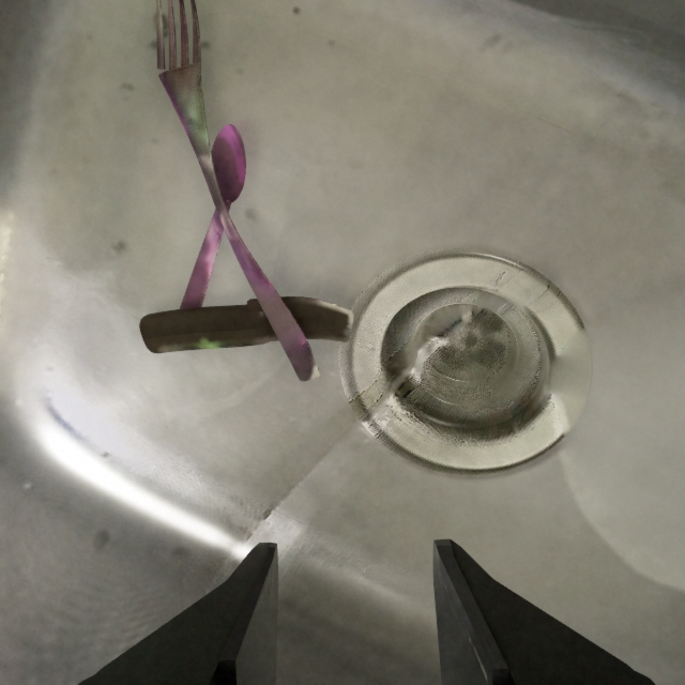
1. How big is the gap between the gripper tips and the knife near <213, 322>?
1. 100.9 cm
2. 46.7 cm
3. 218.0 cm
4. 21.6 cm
4
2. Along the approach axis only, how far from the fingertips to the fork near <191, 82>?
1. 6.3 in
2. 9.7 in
1
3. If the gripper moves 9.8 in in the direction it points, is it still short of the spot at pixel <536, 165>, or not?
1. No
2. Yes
1
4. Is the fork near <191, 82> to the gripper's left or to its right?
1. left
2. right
1
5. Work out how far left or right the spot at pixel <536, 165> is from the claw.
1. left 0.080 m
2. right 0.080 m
2
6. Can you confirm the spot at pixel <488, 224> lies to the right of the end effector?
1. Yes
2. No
1
